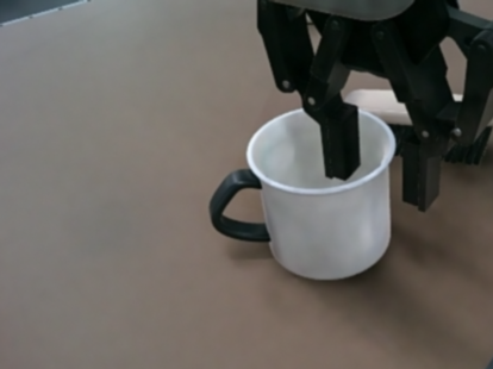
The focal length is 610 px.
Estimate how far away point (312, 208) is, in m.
0.372
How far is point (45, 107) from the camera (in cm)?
62.6
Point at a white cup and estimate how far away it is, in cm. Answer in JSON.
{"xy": [301, 236], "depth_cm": 39.0}
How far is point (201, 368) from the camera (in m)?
0.371
